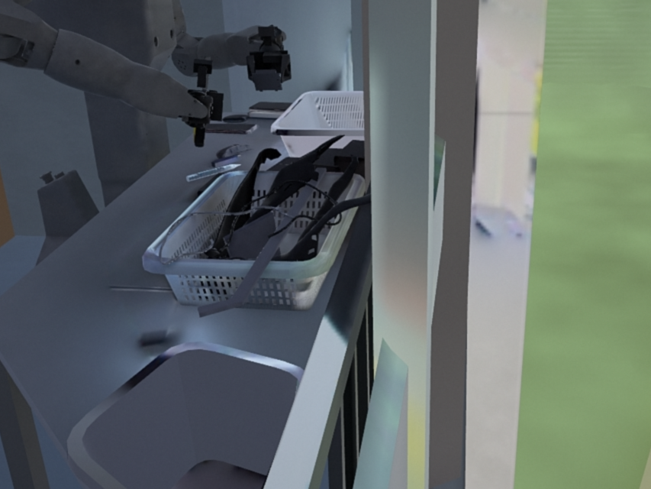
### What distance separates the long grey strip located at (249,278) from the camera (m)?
1.11 m

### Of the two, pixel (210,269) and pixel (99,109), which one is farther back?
pixel (99,109)

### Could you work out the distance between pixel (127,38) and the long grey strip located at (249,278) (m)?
1.15 m

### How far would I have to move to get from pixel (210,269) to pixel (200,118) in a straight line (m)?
0.57 m

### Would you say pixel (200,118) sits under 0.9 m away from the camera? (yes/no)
no

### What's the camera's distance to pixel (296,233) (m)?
1.56 m

